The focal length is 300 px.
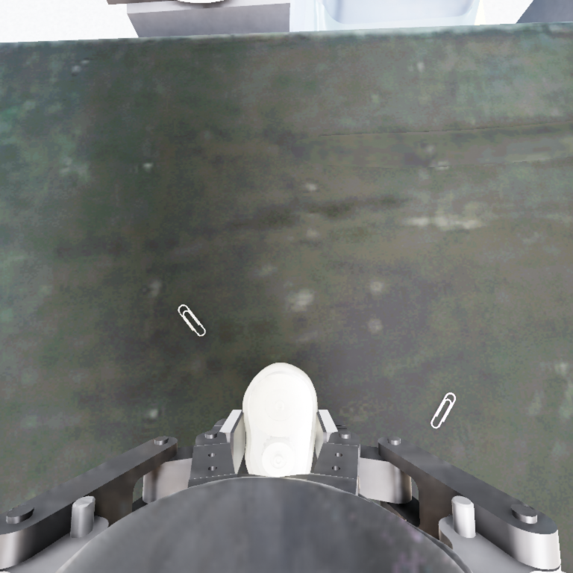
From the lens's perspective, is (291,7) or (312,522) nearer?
(312,522)

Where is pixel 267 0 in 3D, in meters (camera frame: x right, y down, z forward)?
(-0.016, -0.248, 0.261)

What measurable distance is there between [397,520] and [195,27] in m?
0.368

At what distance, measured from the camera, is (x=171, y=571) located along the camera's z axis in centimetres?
2.7

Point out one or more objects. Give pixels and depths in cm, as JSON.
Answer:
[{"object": "white correction tape dispenser", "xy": [285, 429], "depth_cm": 15.7}]

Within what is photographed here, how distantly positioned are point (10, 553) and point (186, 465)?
2.10 inches

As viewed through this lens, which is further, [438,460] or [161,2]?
[161,2]

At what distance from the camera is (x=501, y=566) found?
67 millimetres

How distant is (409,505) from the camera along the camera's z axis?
4.29 inches

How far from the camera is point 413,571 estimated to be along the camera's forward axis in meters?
0.030

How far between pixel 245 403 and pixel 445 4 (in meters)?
0.557

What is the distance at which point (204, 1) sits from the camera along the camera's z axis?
252 millimetres

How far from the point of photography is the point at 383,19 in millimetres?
415

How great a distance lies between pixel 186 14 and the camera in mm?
262

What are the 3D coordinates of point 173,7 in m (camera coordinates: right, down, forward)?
(-0.097, -0.239, 0.258)

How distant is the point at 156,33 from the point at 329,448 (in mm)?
360

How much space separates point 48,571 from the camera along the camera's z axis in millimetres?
66
